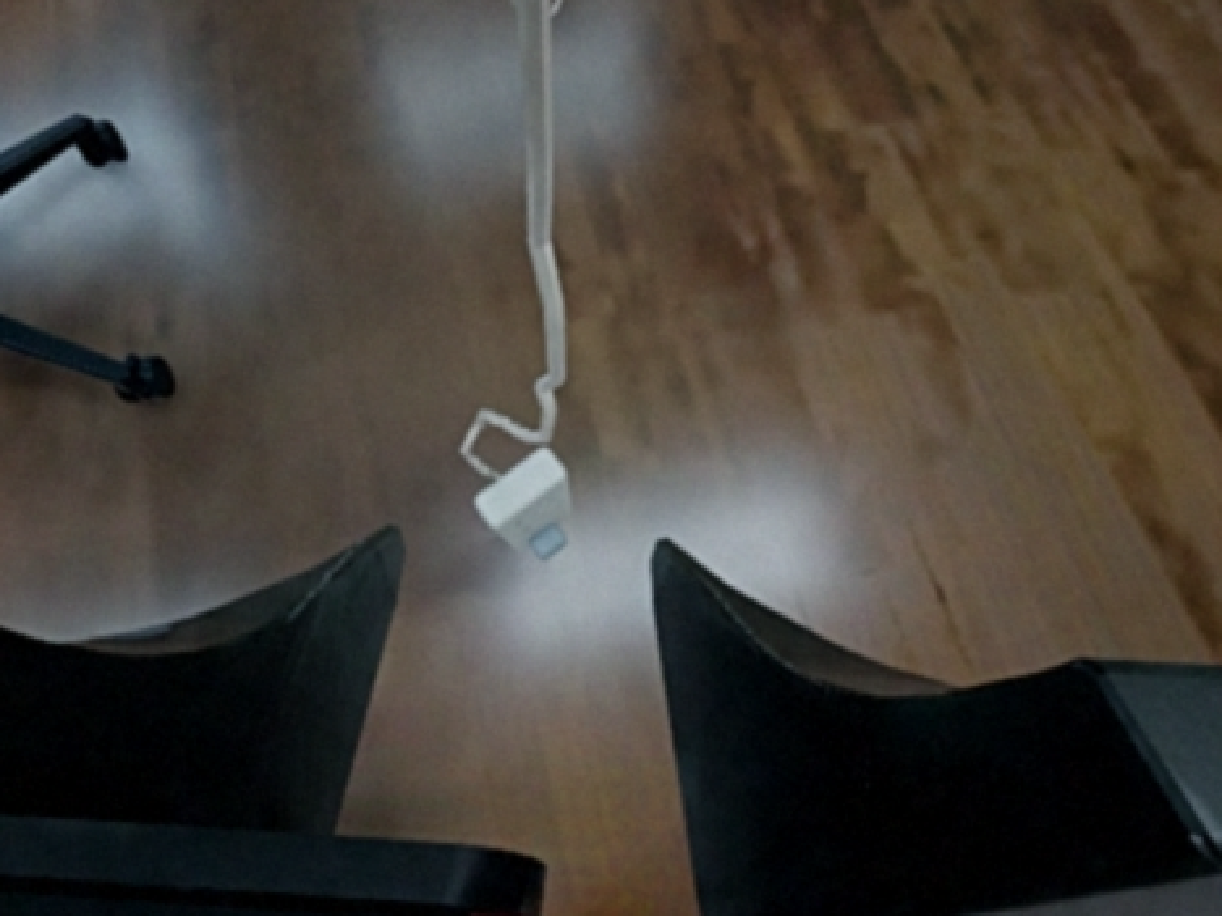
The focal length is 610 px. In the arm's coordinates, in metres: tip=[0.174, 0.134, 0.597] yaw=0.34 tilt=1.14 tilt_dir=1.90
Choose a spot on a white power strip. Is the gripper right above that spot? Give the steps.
White power strip: at (506, 509)
Where the gripper would land: (528, 621)
Offset right in the image ≈ -0.020 m
Offset up in the image ≈ 0.070 m
Image right, in the arm's axes = (cos(yaw), sin(yaw)) = (cos(0.34), sin(0.34)) = (0.943, 0.333)
Image up, in the arm's axes = (-sin(yaw), cos(yaw)) = (-0.333, 0.943)
Move = offset right × image right + offset up × image up = -0.020 × (0.943, 0.333) + 0.070 × (-0.333, 0.943) = (-0.042, 0.059) m
Target = tip + move = (0.174, 0.134) + (-0.042, 0.059) = (0.132, 0.193) m
Length of the move = √((-0.042)² + 0.059²) = 0.072 m
Lined up (within 0.02 m)? 0.072 ≥ 0.02, so no
